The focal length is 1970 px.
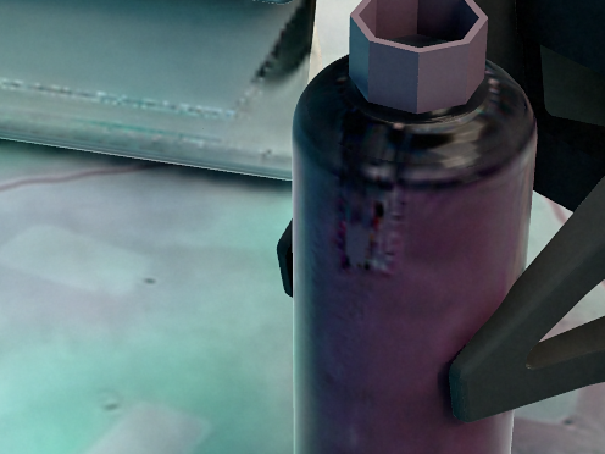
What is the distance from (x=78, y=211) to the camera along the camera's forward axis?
1.723 ft

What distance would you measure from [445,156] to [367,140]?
14mm

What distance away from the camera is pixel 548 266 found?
1.176ft

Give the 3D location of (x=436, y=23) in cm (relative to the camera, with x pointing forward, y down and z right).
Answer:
(35.1, -3.6, 2.4)

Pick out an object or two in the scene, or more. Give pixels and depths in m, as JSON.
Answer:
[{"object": "purple spray bottle", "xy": [400, 187], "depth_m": 0.336}]

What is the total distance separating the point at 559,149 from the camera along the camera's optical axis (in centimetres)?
42.6

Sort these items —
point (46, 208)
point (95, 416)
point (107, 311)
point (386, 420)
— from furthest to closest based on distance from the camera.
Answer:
1. point (46, 208)
2. point (107, 311)
3. point (95, 416)
4. point (386, 420)

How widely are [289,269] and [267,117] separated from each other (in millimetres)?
154

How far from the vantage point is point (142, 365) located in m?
0.475

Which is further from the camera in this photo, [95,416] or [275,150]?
[275,150]

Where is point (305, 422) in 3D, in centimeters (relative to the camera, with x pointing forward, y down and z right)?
(38.3, 3.8, 0.1)

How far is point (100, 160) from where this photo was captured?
0.545 metres

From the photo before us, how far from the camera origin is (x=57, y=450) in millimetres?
450

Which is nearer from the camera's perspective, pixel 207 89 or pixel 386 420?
pixel 386 420

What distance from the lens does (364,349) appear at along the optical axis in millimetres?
359

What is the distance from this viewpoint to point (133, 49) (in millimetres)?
534

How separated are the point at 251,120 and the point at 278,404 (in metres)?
0.098

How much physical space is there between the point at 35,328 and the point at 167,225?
0.053 m
